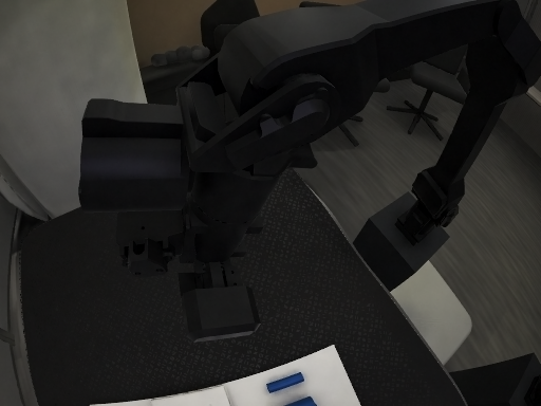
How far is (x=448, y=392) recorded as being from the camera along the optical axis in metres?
0.289

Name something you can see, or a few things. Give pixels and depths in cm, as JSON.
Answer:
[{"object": "thin blue rod", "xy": [284, 381], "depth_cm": 29.6}]

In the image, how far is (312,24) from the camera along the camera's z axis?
109 mm

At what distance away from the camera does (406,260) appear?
43.9 centimetres

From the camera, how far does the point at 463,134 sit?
0.263 m

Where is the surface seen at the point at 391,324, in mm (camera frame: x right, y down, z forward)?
(195, 195, 368)

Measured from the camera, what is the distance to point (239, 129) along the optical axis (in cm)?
10.8

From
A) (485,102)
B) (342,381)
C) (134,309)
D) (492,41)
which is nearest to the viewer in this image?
(492,41)

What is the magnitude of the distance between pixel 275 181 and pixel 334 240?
0.324 meters

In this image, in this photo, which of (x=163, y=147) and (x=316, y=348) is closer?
(x=163, y=147)

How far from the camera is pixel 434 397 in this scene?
28.7 cm

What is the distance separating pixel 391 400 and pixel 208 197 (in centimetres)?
39.1

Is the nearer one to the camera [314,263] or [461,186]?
[461,186]

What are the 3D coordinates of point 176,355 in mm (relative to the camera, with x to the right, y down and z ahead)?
(-134, 219, 322)

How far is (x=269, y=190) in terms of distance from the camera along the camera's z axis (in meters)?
0.172

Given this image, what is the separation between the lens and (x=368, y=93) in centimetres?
12.9

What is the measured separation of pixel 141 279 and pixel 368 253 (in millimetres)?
446

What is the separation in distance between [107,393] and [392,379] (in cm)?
42.9
